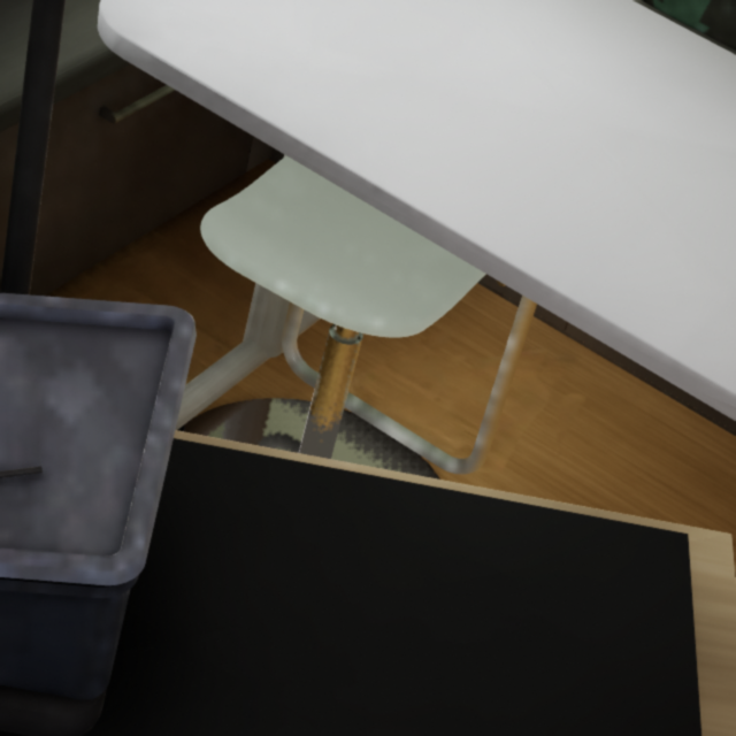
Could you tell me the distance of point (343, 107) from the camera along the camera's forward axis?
3.068m

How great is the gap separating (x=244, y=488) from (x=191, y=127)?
1662 mm

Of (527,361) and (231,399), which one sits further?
(527,361)

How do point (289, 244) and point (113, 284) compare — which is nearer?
point (289, 244)

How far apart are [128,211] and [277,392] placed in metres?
0.432

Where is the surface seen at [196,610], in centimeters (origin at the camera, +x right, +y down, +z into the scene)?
(-16.9, 23.8, 220.3)

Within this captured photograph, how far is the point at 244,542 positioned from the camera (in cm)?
228.8

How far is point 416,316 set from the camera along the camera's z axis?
3031 mm

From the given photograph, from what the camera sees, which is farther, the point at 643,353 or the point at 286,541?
the point at 643,353

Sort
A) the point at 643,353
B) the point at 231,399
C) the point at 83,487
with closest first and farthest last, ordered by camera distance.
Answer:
the point at 83,487 < the point at 643,353 < the point at 231,399

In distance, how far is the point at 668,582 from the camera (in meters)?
2.362

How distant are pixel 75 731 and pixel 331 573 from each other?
0.356 metres

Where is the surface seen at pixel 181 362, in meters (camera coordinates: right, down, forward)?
(-0.174, -0.005, 2.085)

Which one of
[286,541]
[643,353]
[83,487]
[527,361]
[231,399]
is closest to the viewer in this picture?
[83,487]

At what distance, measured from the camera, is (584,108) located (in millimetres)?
3196

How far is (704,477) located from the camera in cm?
379.7

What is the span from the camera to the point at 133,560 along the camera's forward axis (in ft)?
6.178

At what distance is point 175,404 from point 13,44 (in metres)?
1.504

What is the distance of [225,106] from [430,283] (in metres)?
0.378

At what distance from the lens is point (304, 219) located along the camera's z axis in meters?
3.193

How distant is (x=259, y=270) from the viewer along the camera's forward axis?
9.802ft

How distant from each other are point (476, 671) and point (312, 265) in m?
0.989

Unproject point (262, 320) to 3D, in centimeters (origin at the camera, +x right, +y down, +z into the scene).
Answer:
(-17.2, -7.8, 366.5)
